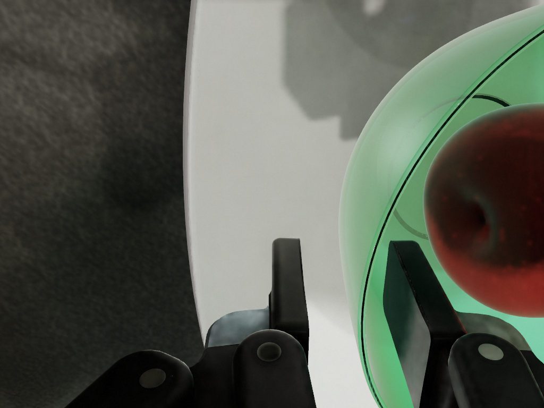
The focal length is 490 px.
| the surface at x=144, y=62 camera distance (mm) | 866 |
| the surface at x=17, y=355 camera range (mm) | 1053 |
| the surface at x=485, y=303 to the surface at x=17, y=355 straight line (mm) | 1114 |
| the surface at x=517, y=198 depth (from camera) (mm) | 146 |
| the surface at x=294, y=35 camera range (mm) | 173 |
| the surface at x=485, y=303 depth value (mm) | 172 |
